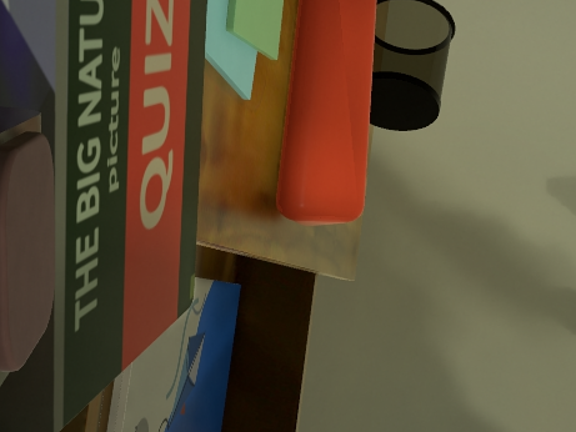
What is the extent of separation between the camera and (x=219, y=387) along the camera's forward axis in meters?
0.938

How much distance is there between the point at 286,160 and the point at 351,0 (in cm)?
11.2

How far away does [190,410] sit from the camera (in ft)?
2.777

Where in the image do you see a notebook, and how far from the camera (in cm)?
(118, 391), 68.7 cm

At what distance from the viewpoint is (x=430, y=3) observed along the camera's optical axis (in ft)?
2.765

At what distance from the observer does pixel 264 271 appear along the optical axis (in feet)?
3.230

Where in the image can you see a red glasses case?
(334,61)

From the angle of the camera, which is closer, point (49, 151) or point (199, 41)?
point (49, 151)

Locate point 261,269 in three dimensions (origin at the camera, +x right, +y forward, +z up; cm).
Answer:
(-2.7, 98.5, -5.6)

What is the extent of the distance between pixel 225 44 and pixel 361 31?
0.190m

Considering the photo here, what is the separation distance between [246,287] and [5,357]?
2.849ft

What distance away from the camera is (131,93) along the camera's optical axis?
31.1 centimetres

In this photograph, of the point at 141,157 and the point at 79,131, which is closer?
the point at 79,131

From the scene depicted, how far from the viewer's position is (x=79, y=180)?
27.9 cm

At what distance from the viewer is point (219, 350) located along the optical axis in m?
0.921

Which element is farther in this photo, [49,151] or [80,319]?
[80,319]

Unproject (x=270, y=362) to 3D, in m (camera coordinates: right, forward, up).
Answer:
(-0.018, 0.974, -0.152)

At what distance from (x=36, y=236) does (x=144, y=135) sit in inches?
7.72

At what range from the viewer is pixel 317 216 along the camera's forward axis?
600 millimetres
